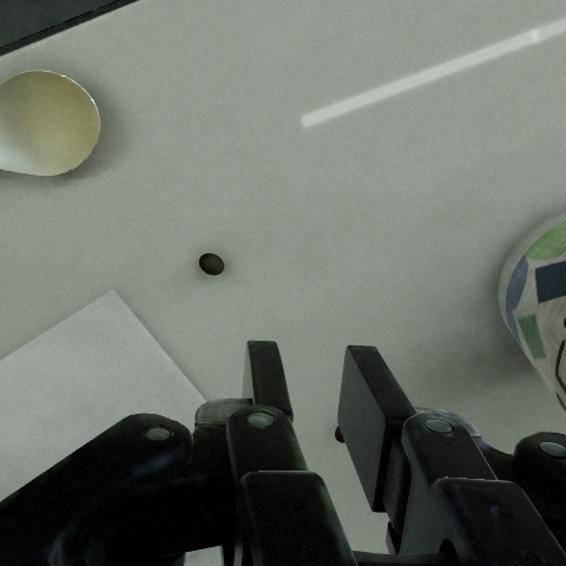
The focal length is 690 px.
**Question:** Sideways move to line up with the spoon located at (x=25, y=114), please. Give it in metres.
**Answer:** 0.087 to the left

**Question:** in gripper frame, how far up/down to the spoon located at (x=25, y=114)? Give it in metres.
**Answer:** 0.055 up

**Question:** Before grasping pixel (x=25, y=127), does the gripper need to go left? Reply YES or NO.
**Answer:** YES

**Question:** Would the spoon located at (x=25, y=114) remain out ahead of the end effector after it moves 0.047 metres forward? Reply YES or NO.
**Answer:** YES

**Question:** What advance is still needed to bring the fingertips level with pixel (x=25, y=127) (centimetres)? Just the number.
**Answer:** 9.7

